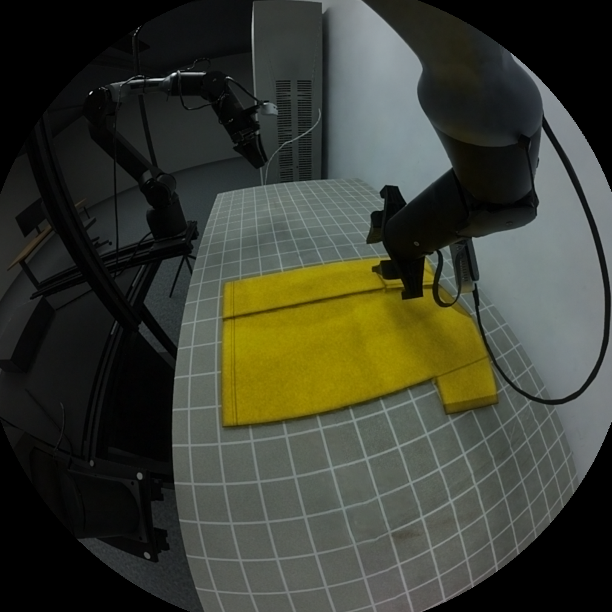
Q1. When you look at this picture and think about how far things are from the camera, which would you say is nearer, the box near (51,310) or the yellow folded cloth near (289,365)?
A1. The yellow folded cloth is closer to the camera.

Q2. When you look at this picture and think about how far things are from the camera, which would you say is nearer, the point at (432,264) or the point at (433,218)?
A2. The point at (433,218) is closer to the camera.

Q3. When you look at this picture and think about how far things are from the camera, which would you say is nearer, the point at (404,156) or the point at (211,517)?
A3. The point at (211,517) is closer to the camera.

Q4. When you look at this picture and think about how far things are from the camera, which would you say is nearer, the point at (473,256) or the point at (263,97)?
A4. The point at (473,256) is closer to the camera.

Q5. The point at (440,494) — depth?
A5. Maybe 15.3 centimetres.

Q6. In three-dimensional space, how far apart are the box near (51,310) and the yellow folded cloth near (289,365)?
A6. That's roughly 76.4 centimetres.

Q7. Roughly how far is the point at (433,218) from the point at (473,256) in the actual scene?
A7. I'd say 11.4 centimetres.

